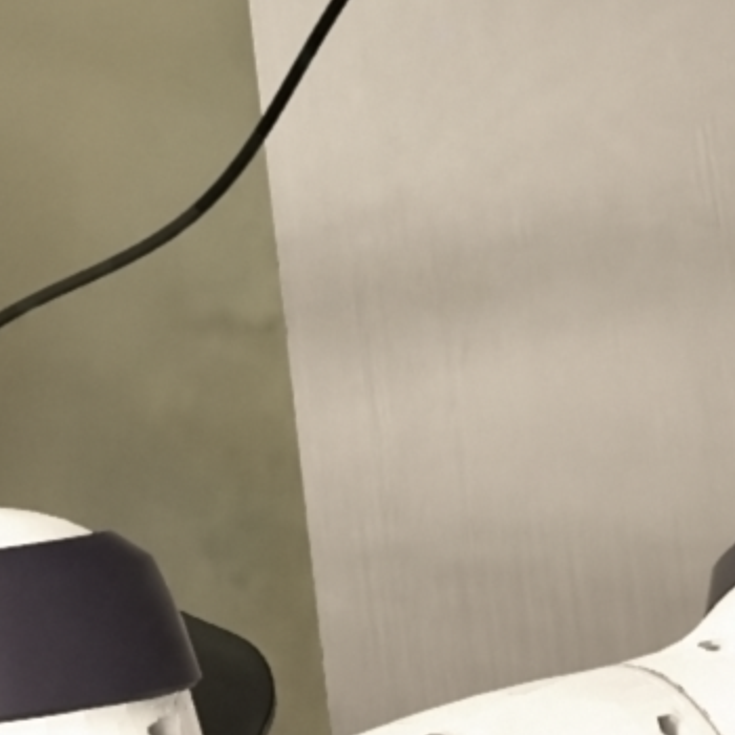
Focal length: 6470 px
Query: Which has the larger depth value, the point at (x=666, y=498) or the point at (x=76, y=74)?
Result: The point at (x=76, y=74) is more distant.
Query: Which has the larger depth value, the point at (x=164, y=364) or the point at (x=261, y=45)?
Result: The point at (x=164, y=364) is more distant.
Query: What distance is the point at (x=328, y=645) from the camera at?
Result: It's about 2.10 m away.
